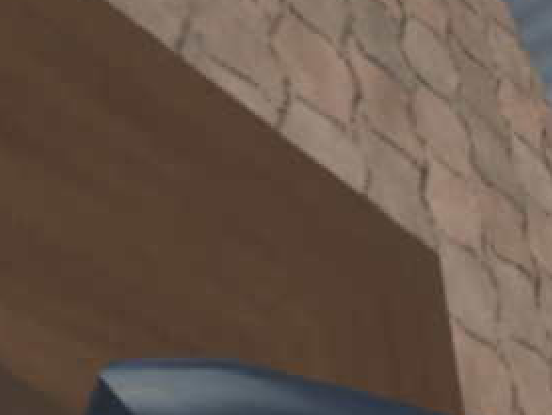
**Question:** How far does the spot at (174, 365) lie from the point of view of this shot?
**Answer:** 12.6 cm or so.

**Question:** Between the spot at (350, 397) and the spot at (229, 395), how far is it?
**Answer:** Looks like 1.5 cm.

**Question:** How far off is the spot at (187, 393) from whoever took this picture?
**Answer:** Its depth is about 10.5 cm.

